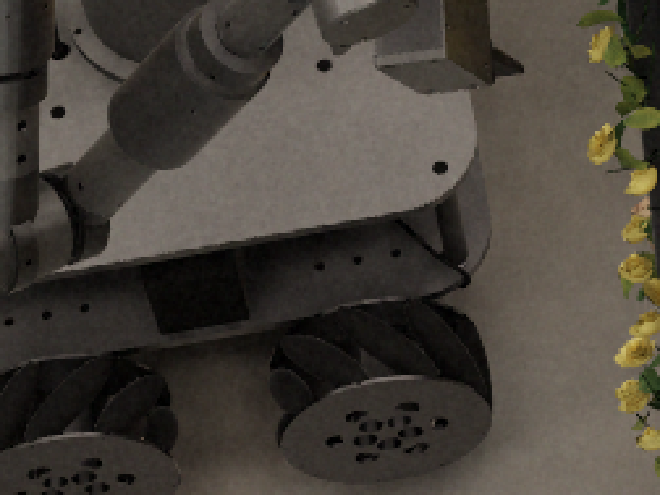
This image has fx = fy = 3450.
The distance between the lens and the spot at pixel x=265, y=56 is 1.9 m.
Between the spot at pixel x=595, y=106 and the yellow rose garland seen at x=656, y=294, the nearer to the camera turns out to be the yellow rose garland seen at x=656, y=294.
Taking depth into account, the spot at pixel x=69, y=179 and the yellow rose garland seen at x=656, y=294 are 0.5 m apart.
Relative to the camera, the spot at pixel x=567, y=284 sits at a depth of 3.0 m.
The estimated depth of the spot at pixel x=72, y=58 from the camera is 2.8 m.
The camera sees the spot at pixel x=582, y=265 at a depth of 3.0 m.
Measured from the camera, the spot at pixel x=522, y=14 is 3.2 m away.
